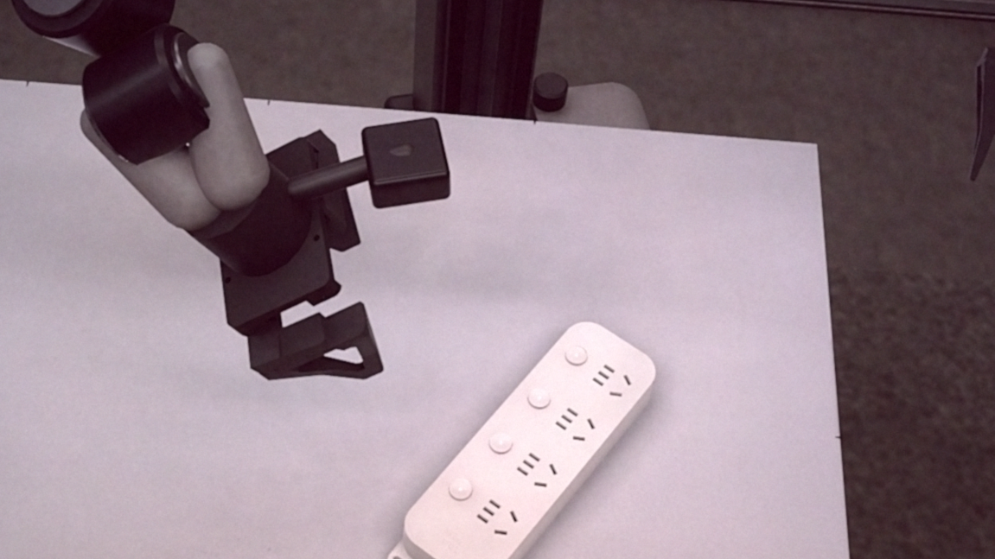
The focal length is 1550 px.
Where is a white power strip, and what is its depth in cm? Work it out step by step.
Position in the image: (521, 458)
Edges: (479, 430), (566, 501)
Size in pixels = √((566 - 479)² + (501 - 430)²) = 112 px
Actual size ≈ 7.2 cm
Depth = focal length · actual size / size in pixels = 1550 · 7.2 / 112 = 99.6 cm
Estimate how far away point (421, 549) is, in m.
0.94
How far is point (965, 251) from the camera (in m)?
1.92
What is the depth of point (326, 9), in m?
2.10
